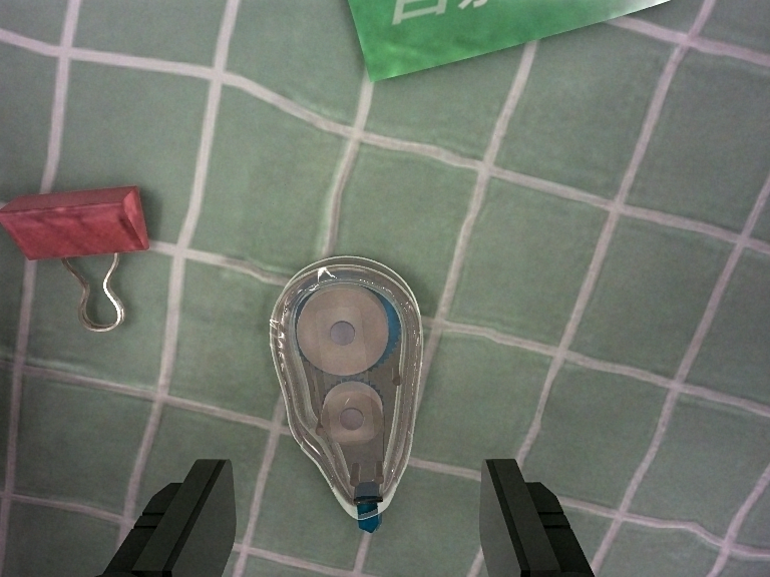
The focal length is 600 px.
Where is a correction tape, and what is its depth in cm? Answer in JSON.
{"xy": [324, 376], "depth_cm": 17.0}
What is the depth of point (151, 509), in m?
0.120
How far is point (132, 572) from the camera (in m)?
0.098
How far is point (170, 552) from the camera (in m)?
0.102
